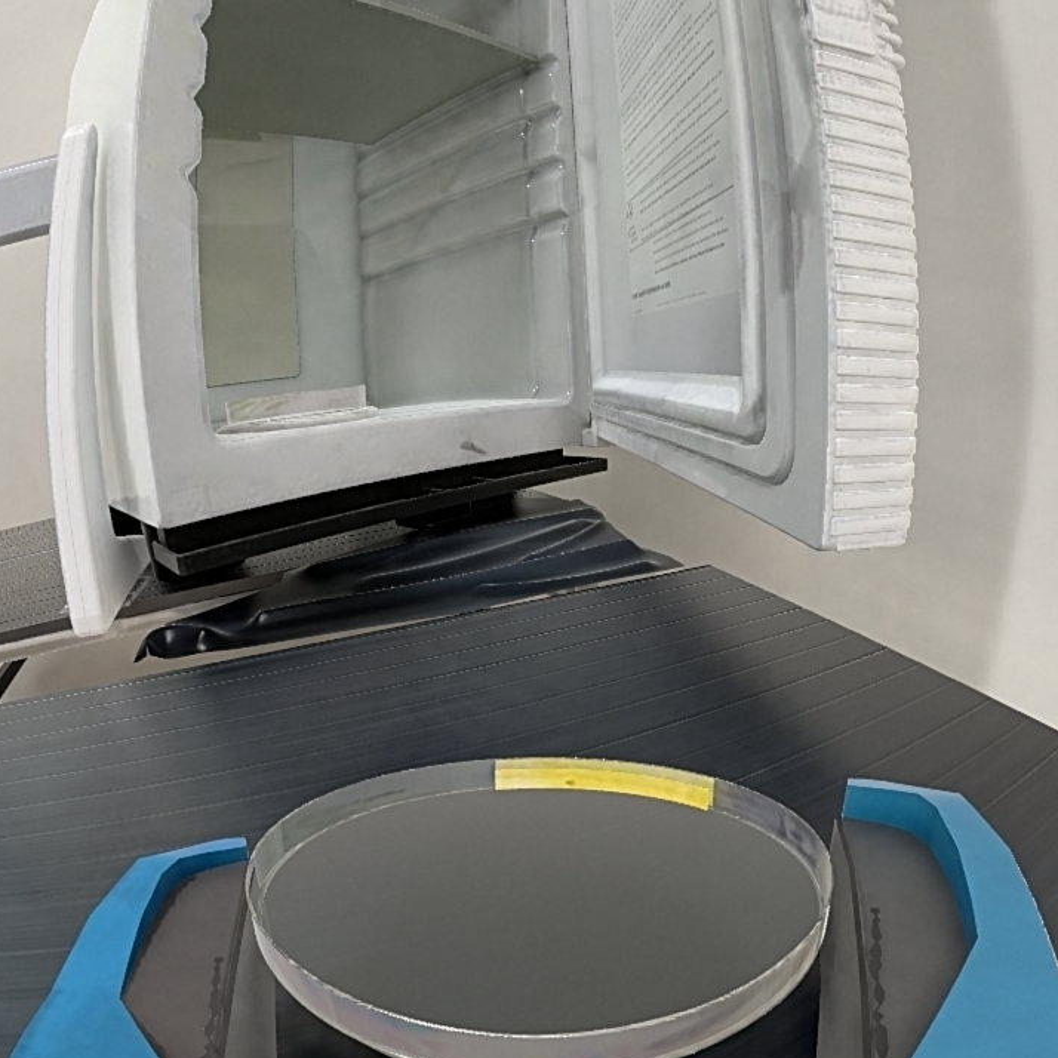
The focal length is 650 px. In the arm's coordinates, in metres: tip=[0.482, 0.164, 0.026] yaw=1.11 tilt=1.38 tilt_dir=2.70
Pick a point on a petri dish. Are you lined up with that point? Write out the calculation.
Petri dish: at (248, 418)
Going straight down, the gripper lands at: (549, 986)
Offset right in the image ≈ -0.168 m
Offset up in the image ≈ 0.264 m
Image right, in the arm's axes = (cos(yaw), sin(yaw)) = (cos(1.11), sin(1.11)) = (0.445, 0.896)
Image up, in the arm's axes = (-sin(yaw), cos(yaw)) = (-0.896, 0.445)
Move = offset right · image right + offset up · image up = -0.168 · (0.445, 0.896) + 0.264 · (-0.896, 0.445) = (-0.311, -0.033) m
Target = tip + move = (0.482, 0.164) + (-0.311, -0.033) = (0.171, 0.131) m
Distance to move = √((-0.311)² + (-0.033)²) = 0.313 m
Lined up (within 0.02 m)? 0.313 ≥ 0.02, so no
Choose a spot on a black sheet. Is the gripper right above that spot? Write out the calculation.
Black sheet: at (414, 586)
Going straight down, the gripper lands at: (549, 986)
Offset right in the image ≈ -0.066 m
Offset up in the image ≈ 0.203 m
Image right, in the arm's axes = (cos(yaw), sin(yaw)) = (cos(1.11), sin(1.11)) = (0.445, 0.896)
Image up, in the arm's axes = (-sin(yaw), cos(yaw)) = (-0.896, 0.445)
Move = offset right · image right + offset up · image up = -0.066 · (0.445, 0.896) + 0.203 · (-0.896, 0.445) = (-0.211, 0.031) m
Target = tip + move = (0.482, 0.164) + (-0.211, 0.031) = (0.271, 0.195) m
Distance to move = √((-0.211)² + 0.031²) = 0.213 m
Lined up (within 0.02 m)? 0.213 ≥ 0.02, so no
